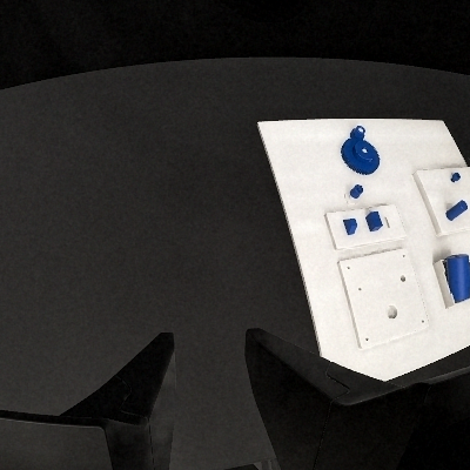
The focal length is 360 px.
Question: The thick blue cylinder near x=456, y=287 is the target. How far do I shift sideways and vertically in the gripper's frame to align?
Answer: The gripper should go 14.1 in to the right and 3.5 in down.

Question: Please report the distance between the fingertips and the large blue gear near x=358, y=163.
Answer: The large blue gear near x=358, y=163 is 17.6 in away.

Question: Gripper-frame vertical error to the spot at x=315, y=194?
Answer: That's 0.6 in up, gripper frame.

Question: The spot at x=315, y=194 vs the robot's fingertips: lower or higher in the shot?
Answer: In the shot, the spot at x=315, y=194 appears higher than the robot's fingertips.

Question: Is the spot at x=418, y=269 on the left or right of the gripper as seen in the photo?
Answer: Right!

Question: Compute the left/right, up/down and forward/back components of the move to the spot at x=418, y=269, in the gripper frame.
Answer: The hand-frame displacement from the fingertips to the spot at x=418, y=269 is 12.7 in to the right, 3.0 in down and 10.9 in forward.

